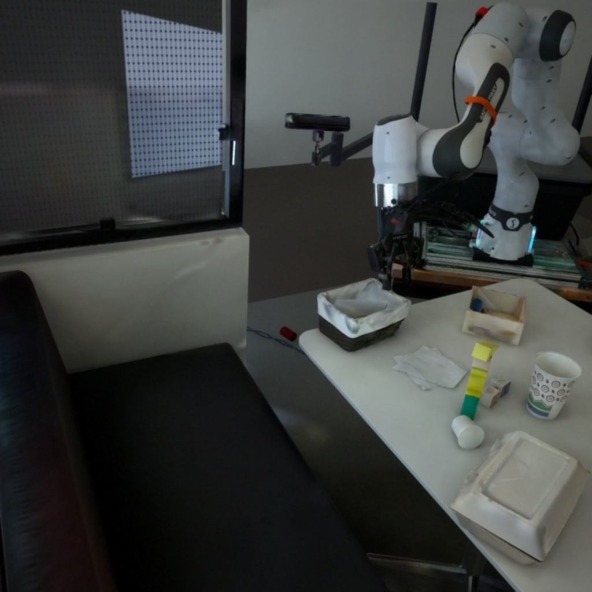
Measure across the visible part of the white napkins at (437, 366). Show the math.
Real size ≈ 12.5 cm
Opposite edges: (408, 356), (463, 376)
Size in the image = √((463 − 408)² + (376 − 356)²) = 59 px
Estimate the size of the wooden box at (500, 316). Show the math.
Real size ≈ 13.1 cm
Opposite edges: (467, 308), (524, 322)
Size in the image = √((524 − 467)² + (322 − 308)²) = 59 px
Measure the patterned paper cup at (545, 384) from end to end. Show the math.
Real size ≈ 13.3 cm
Opposite edges: (529, 412), (564, 354)
Size in the image = √((564 − 529)² + (412 − 354)²) = 68 px
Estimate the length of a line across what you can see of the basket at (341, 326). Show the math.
Real size ≈ 22.1 cm
Opposite edges: (318, 327), (410, 300)
Size in the image = √((410 − 318)² + (327 − 300)²) = 96 px
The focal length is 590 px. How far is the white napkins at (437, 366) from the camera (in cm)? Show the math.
Depth = focal length × real size / size in the image = 590 × 12.5 / 59 = 125.0 cm
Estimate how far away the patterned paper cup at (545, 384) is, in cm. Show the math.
Depth = focal length × real size / size in the image = 590 × 13.3 / 68 = 115.4 cm
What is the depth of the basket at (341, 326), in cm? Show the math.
Depth = focal length × real size / size in the image = 590 × 22.1 / 96 = 135.8 cm
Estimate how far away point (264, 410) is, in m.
1.53
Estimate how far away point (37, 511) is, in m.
0.81
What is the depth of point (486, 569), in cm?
169.9
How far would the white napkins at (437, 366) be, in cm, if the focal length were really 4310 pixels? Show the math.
Depth = focal length × real size / size in the image = 4310 × 12.5 / 59 = 913.1 cm
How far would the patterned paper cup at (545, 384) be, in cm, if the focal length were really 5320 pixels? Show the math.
Depth = focal length × real size / size in the image = 5320 × 13.3 / 68 = 1040.5 cm
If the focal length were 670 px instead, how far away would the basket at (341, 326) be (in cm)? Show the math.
Depth = focal length × real size / size in the image = 670 × 22.1 / 96 = 154.2 cm
